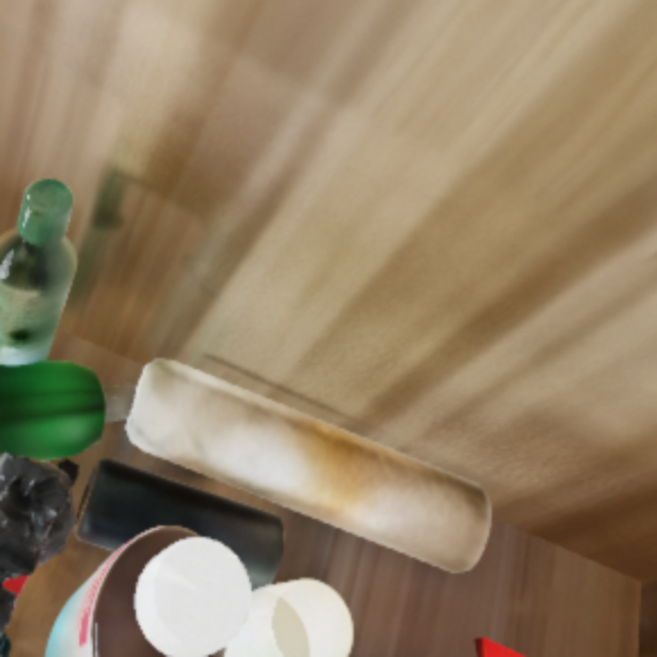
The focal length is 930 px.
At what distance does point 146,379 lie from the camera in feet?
1.36

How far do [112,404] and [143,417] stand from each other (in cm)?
1.7

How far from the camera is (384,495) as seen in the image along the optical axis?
1.437 ft

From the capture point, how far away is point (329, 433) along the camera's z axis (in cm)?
43.8

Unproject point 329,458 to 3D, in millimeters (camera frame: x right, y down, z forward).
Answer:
(-1, 57, 432)

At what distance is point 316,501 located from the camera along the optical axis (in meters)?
0.43

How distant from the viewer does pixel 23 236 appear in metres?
0.32

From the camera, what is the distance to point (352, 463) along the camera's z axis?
0.43 meters

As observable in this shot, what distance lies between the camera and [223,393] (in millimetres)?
423

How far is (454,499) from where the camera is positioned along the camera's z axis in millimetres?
449

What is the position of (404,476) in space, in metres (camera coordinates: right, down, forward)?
(0.032, 0.066, 0.443)

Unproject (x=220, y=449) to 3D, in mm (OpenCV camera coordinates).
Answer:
(-49, 53, 419)

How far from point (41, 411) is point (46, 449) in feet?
0.06

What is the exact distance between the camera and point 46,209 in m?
0.31
